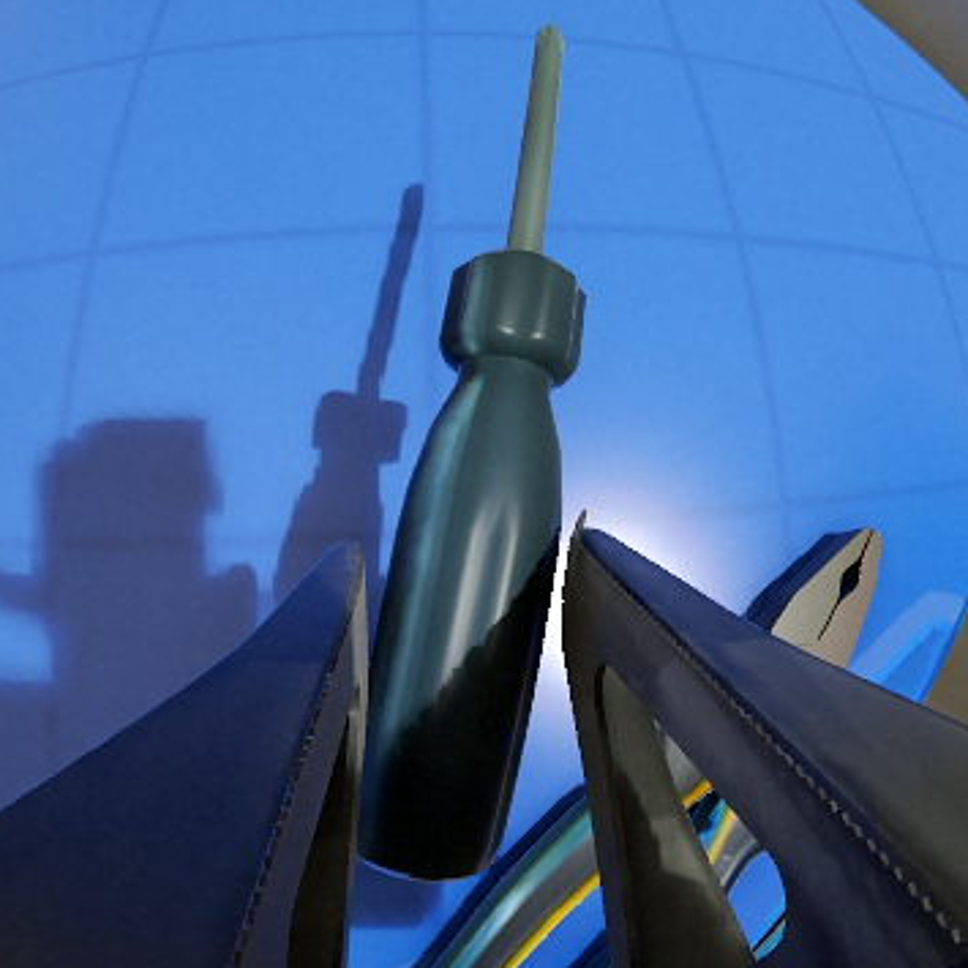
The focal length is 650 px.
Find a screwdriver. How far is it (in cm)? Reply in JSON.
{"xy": [432, 688], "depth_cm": 7.6}
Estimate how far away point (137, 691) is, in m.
0.152
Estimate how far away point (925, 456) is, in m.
0.176
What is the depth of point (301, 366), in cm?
17.4
